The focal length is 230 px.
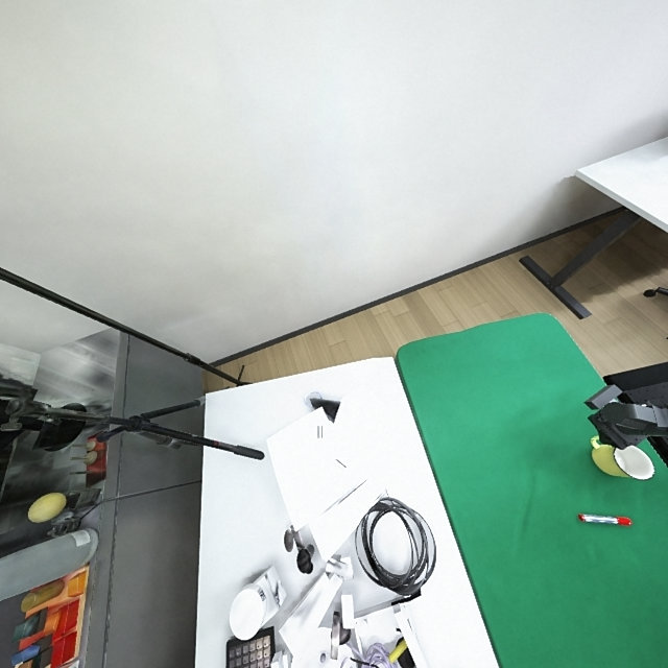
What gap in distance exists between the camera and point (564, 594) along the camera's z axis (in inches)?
24.63

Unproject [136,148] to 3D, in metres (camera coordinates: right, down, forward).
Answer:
(-0.588, -0.550, 0.674)

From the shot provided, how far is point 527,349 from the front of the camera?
937 mm

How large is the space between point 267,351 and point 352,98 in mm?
1575

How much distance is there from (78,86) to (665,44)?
2157mm

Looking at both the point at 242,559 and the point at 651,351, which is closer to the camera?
the point at 242,559

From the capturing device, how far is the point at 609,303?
171.8 cm

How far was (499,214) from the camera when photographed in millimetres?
1514

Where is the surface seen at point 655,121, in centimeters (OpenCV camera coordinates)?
(185.9, -122.6, 130.9)

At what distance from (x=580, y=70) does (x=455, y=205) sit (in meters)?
0.594

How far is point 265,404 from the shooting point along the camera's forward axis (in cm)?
97.9

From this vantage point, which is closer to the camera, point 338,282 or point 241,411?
point 241,411

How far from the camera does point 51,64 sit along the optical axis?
516 mm

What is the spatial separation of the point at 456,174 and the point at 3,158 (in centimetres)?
162.2

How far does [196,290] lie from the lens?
117.4 centimetres

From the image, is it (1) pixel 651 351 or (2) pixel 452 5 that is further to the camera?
(1) pixel 651 351

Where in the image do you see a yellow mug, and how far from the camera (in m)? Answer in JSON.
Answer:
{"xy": [611, 462], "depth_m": 0.690}

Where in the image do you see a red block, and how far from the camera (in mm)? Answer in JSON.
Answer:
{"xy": [58, 653], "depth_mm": 617}

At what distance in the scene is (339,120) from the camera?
31.03 inches
